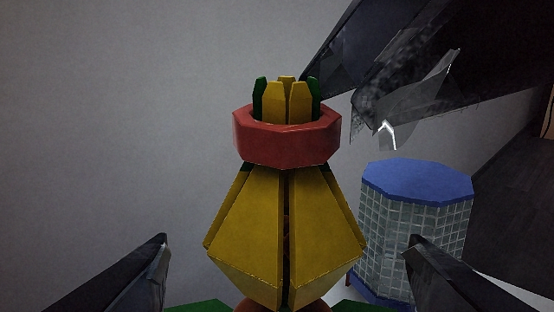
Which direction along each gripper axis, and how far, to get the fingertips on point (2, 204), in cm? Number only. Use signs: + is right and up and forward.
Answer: [-30.6, -16.0, 28.1]
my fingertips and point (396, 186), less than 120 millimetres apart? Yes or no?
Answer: No
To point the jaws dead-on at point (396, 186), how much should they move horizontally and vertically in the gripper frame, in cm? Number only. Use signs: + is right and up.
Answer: [7.2, -5.4]
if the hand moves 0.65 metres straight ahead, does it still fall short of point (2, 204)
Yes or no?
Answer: No
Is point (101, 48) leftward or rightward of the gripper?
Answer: left
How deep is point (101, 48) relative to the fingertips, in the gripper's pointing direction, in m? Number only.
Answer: 0.393
